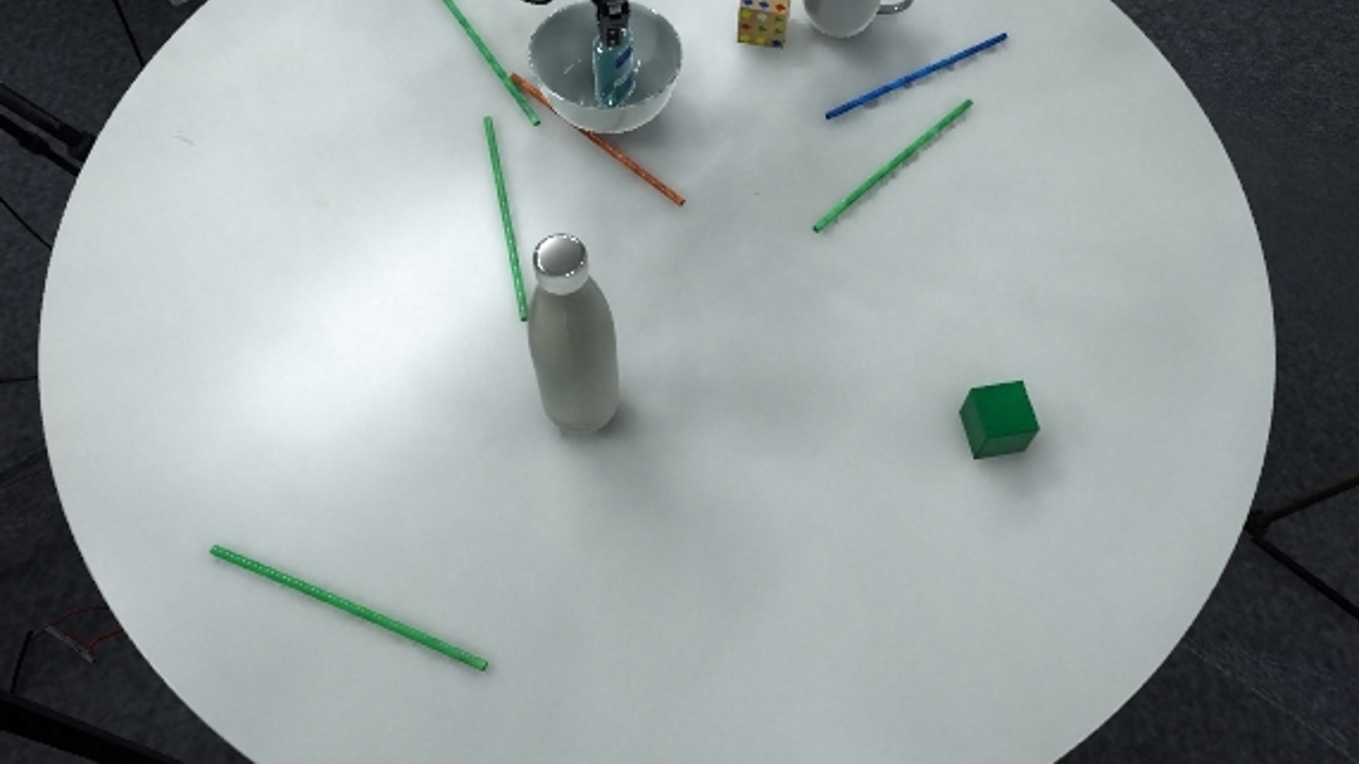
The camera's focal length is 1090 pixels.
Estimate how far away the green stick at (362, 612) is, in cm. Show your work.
True size: about 24.9 cm
Opposite edges: (211, 548), (486, 666)
Apparent size = sqrt((486 - 211)^2 + (666 - 548)^2) = 299 px
Depth = focal length * true size / apparent size = 1090 * 24.9 / 299 = 90.8 cm
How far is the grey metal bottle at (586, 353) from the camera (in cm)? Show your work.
True size: about 6.5 cm
Opposite edges: (533, 363), (616, 348)
Apparent size = sqrt((616 - 533)^2 + (363 - 348)^2) = 84 px
Depth = focal length * true size / apparent size = 1090 * 6.5 / 84 = 84.3 cm
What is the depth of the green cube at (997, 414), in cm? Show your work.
True size: about 6.4 cm
Opposite edges: (990, 385), (1007, 454)
Apparent size = sqrt((1007 - 990)^2 + (454 - 385)^2) = 71 px
Depth = focal length * true size / apparent size = 1090 * 6.4 / 71 = 98.3 cm
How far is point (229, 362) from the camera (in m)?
0.984
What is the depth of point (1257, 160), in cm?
214.9
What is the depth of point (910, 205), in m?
1.124
